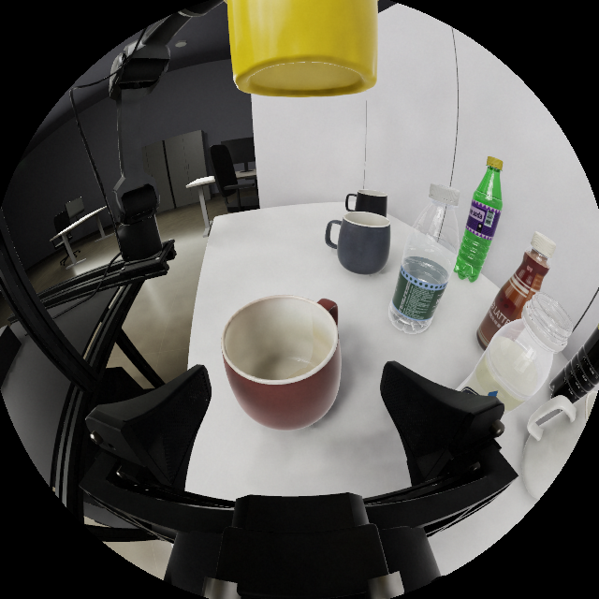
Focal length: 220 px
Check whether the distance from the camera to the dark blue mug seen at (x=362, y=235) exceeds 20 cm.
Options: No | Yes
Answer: Yes
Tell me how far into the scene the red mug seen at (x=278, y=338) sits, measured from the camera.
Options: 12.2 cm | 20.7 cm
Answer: 20.7 cm
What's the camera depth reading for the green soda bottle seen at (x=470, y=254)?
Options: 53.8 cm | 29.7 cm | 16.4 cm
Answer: 29.7 cm
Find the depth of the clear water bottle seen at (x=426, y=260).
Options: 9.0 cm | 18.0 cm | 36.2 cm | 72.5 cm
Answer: 18.0 cm
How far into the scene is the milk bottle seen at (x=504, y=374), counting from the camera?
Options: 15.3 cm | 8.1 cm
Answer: 8.1 cm
